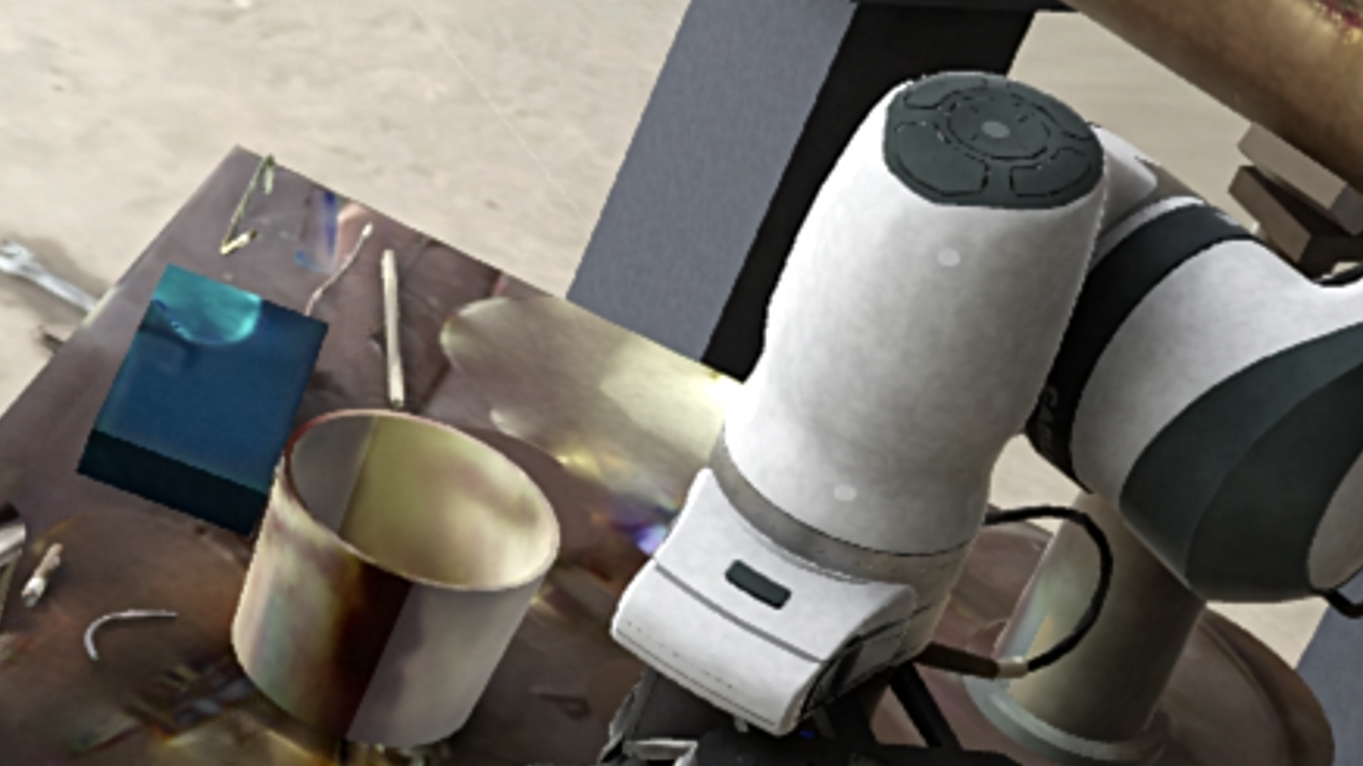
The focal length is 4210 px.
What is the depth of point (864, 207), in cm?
126.1
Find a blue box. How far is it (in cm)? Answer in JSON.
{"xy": [170, 433], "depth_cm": 164.9}
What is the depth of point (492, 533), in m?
1.618
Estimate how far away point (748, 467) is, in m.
1.301
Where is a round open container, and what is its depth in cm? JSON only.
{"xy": [401, 501], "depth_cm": 162.8}
